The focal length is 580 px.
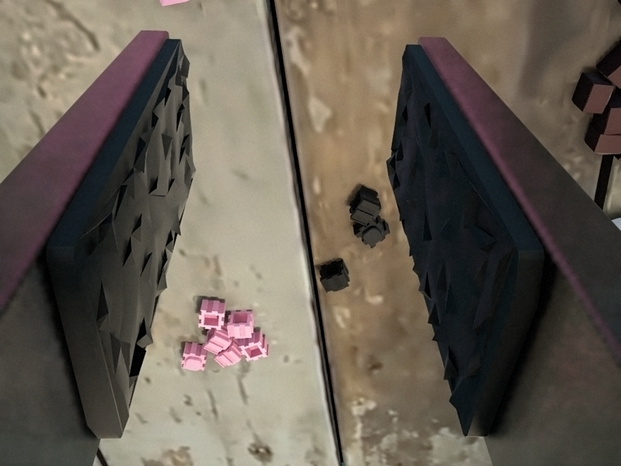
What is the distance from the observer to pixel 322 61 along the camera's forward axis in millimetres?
149

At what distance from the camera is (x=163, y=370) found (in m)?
0.211

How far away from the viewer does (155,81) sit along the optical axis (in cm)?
6.9

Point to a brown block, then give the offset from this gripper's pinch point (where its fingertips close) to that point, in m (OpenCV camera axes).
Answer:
(592, 138), offset (0.079, -0.007, 0.067)

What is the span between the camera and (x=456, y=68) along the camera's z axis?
0.074 m

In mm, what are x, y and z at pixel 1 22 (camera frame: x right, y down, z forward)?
(-75, -51, 142)

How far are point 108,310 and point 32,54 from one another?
0.406 ft

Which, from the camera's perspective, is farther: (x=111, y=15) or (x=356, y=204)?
(x=356, y=204)

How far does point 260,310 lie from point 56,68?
9.6 cm

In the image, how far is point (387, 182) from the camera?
16.9 cm

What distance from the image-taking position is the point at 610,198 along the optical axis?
6.84 inches

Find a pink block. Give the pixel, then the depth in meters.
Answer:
(242, 330), 0.191 meters

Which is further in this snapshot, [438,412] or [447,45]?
[438,412]

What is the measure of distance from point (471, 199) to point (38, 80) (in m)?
0.134

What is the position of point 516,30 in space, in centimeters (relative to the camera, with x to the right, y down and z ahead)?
(5.1, -5.1, 14.5)

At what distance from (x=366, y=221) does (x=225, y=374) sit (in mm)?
85

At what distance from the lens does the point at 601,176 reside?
0.175m

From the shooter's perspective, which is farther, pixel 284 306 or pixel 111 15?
pixel 284 306

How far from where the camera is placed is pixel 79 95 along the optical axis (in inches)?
6.00

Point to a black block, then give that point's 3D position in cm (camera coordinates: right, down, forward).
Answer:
(370, 203), at (1.7, -0.8, 16.4)
